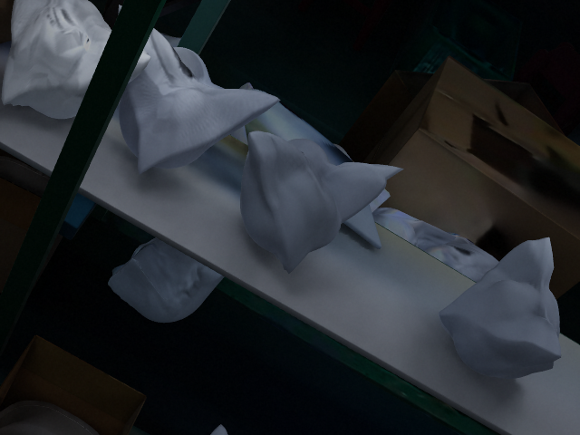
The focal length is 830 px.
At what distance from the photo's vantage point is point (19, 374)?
3.967 feet

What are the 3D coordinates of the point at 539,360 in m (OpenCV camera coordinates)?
(0.359, 0.205, 1.186)

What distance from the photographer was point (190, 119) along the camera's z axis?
46.50 inches

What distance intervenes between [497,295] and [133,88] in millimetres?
623

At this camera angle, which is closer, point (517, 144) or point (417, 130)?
point (417, 130)

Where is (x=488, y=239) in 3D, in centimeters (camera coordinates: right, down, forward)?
(46.8, 5.2, 195.0)

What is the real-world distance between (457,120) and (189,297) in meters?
0.812

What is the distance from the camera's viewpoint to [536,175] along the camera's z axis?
6.386 ft

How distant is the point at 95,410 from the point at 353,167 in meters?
0.522

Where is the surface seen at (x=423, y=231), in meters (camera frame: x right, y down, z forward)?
(0.300, 0.032, 1.854)

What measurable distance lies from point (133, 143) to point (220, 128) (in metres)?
0.135

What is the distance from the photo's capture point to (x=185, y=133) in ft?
3.887

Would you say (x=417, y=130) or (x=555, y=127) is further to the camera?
(x=555, y=127)

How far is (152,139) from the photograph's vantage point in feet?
3.886

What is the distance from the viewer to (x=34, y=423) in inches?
49.40

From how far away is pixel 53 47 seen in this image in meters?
1.127

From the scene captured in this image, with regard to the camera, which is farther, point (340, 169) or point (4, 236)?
point (4, 236)

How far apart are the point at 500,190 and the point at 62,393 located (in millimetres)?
1083

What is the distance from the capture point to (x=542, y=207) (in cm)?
187.0

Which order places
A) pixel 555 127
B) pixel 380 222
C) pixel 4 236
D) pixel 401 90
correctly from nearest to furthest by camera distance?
pixel 4 236, pixel 380 222, pixel 401 90, pixel 555 127

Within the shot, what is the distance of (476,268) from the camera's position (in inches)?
73.47

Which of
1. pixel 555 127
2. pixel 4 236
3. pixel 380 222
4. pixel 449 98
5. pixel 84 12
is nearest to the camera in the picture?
pixel 84 12

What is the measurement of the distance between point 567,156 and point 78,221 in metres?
1.353
